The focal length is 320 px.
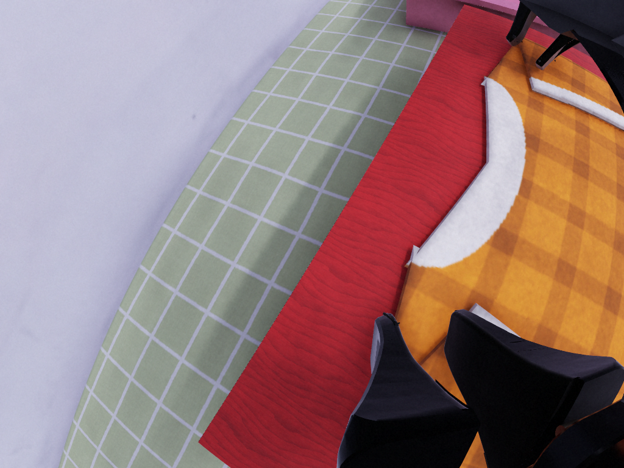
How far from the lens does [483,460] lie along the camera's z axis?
0.356 feet

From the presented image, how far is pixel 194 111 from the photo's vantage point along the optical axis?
11.57 inches

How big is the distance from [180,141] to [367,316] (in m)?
0.250

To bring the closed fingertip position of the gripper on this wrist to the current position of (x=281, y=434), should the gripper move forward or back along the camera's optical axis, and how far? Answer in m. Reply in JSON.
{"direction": "forward", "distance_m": 0.019}

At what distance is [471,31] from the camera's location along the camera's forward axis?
229 mm

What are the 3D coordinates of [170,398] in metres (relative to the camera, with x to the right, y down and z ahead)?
(-0.117, 0.137, 0.225)

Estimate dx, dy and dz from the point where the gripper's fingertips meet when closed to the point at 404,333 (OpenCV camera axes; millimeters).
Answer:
(2, 9, 25)

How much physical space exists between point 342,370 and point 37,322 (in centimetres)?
24.8

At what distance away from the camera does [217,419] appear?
0.476 feet

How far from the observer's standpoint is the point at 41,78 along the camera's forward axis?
14.1 cm

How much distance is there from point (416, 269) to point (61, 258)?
261 mm

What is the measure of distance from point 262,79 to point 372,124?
0.497 feet

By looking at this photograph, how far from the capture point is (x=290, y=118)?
31.6cm

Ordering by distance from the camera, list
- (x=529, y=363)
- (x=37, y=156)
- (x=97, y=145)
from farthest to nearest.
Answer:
(x=97, y=145) → (x=37, y=156) → (x=529, y=363)

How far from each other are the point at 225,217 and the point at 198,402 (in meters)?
0.162

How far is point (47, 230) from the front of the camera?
0.186 m

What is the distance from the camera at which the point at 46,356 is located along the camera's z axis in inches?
8.02

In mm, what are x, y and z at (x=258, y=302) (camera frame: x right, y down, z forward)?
(-43, 54, 247)

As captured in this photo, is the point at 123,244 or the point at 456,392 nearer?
the point at 456,392

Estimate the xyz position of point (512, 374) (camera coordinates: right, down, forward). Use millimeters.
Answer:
(55, 39, 71)

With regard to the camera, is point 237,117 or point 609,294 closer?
point 609,294

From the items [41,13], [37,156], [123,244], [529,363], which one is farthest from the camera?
[123,244]

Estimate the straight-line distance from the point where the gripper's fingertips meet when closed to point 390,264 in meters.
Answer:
0.050

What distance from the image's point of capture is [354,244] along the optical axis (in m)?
0.171

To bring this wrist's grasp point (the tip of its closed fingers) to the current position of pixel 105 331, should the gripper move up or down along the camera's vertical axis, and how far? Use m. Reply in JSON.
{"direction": "down", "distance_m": 0.062}

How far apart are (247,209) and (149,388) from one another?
0.600 ft

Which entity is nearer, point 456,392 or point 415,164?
point 456,392
